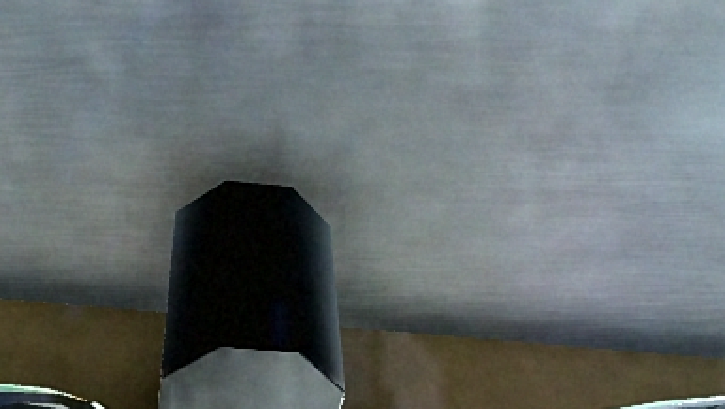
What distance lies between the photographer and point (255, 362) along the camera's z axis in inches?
4.17

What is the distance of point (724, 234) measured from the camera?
156 millimetres

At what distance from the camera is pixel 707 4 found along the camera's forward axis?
130 millimetres

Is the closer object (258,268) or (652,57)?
(258,268)

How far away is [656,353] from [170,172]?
3.20 inches

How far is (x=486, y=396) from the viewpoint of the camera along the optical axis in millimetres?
149

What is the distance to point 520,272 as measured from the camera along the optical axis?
0.516ft

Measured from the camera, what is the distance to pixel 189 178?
0.461 feet

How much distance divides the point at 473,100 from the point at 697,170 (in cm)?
3.5

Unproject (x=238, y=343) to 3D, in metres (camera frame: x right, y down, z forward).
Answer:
(-0.013, 0.014, 0.105)

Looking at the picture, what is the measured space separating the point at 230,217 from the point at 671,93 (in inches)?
2.41

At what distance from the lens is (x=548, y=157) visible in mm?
143

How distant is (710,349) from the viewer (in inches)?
6.78

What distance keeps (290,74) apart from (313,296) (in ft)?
0.104

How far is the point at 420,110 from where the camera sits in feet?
0.448

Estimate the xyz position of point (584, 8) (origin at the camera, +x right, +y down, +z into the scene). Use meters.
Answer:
(0.027, -0.024, 0.129)

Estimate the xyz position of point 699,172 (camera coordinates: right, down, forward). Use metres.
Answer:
(0.047, -0.004, 0.147)

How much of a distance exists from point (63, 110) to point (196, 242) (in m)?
0.029

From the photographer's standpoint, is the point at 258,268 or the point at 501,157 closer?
the point at 258,268

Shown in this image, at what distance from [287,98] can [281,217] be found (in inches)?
0.77
